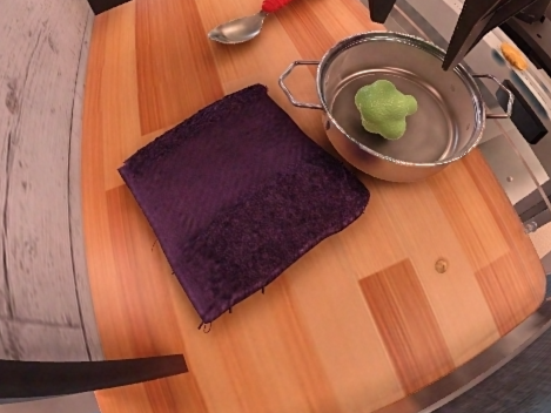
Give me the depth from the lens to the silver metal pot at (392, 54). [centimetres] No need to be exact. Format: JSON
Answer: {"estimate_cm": 18}
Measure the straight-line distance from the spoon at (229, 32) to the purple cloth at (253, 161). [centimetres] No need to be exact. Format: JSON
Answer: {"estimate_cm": 12}
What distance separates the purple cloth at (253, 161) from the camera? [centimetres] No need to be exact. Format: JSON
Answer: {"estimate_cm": 16}
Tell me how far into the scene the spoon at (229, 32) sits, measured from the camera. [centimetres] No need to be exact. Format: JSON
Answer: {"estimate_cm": 21}
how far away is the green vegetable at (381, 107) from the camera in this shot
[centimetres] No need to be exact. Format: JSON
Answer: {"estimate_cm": 15}
